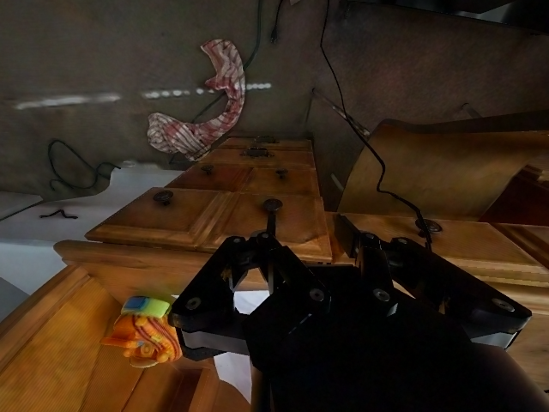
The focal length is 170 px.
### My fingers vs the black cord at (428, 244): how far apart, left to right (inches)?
right: 5.8

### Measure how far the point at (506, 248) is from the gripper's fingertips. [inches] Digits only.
11.0

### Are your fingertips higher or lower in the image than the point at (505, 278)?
higher

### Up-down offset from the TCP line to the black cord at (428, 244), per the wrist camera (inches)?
down: 1.4

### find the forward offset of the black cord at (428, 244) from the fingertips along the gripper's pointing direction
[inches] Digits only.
0.7

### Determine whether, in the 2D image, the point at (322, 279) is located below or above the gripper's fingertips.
below

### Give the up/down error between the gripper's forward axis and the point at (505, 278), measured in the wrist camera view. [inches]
down: 2.9

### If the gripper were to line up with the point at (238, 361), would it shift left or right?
left

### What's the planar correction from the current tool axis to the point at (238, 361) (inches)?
left: 3.7, then down: 11.3

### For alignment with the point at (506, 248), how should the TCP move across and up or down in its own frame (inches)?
right: 10.7, then down: 2.2

